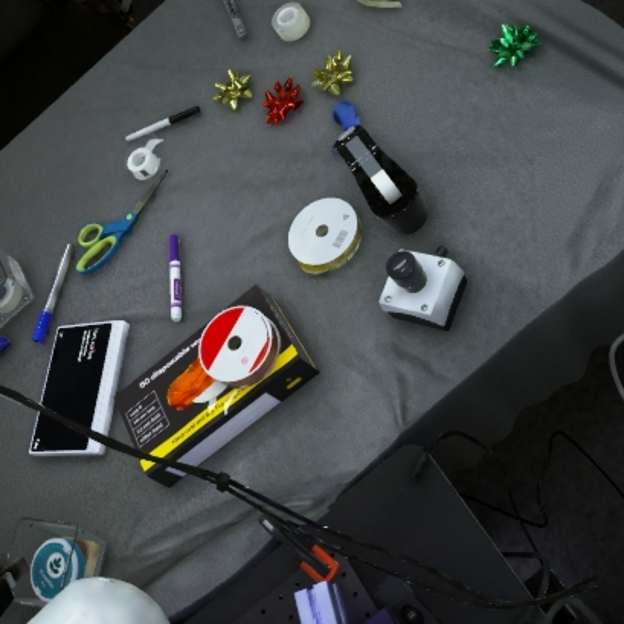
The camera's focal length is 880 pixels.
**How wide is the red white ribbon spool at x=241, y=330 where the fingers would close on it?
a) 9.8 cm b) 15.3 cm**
a

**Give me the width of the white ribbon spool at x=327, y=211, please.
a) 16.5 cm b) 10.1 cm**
b

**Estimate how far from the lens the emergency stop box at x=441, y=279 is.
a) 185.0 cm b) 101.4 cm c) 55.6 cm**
b

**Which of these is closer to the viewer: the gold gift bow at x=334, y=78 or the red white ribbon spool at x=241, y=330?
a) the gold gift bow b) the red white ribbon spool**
b

